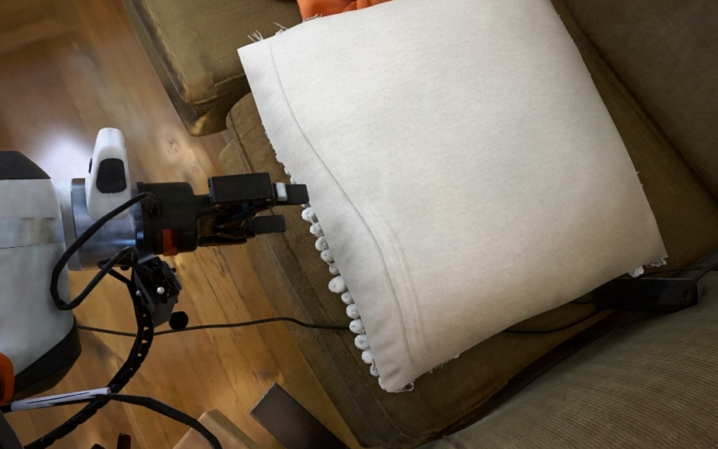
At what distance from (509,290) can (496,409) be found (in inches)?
7.45

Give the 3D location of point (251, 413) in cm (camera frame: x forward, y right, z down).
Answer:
(84.2, -20.0, 35.2)

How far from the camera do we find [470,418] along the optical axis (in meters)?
0.62

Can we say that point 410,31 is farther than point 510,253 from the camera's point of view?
Yes

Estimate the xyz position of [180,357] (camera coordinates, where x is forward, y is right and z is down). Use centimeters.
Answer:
(96.0, -37.6, 28.1)

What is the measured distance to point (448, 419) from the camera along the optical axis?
0.54 metres

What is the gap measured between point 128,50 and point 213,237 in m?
0.88

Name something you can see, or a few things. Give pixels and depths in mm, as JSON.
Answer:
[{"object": "black cable", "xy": [243, 324], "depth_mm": 624}, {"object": "white pillow", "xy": [537, 203], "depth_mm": 475}]

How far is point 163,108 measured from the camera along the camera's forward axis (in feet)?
3.68

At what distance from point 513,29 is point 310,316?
1.430ft

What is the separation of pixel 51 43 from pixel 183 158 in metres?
0.46

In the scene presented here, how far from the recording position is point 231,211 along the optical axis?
46.6 centimetres

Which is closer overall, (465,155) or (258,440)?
(465,155)

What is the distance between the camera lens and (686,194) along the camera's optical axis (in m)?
0.69

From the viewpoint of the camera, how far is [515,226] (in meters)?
0.47

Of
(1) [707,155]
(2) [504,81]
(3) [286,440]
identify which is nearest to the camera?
(2) [504,81]

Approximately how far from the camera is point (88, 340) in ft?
3.12

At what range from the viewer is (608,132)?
533 mm
